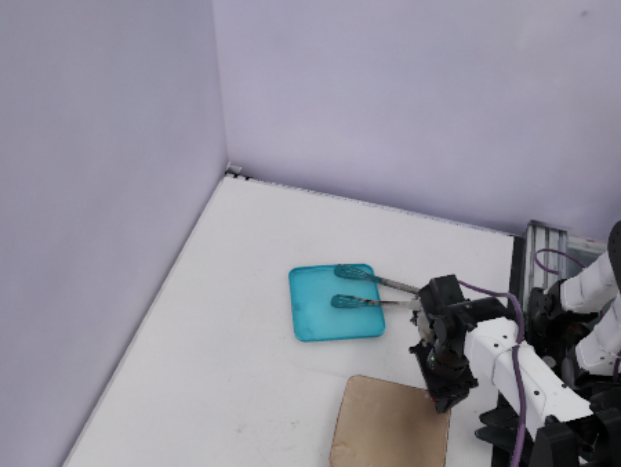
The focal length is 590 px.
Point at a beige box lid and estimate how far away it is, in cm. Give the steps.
Location: (385, 453)
Edge pixels: (335, 422), (446, 447)
Span in the image = √((446 - 335)² + (447 - 422)²) = 114 px
True span ≈ 18.8 cm
Distance from the camera = focal length × true span / span in the image = 590 × 18.8 / 114 = 97.3 cm
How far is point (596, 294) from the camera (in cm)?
95.5
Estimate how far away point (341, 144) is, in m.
1.35
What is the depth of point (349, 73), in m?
1.21
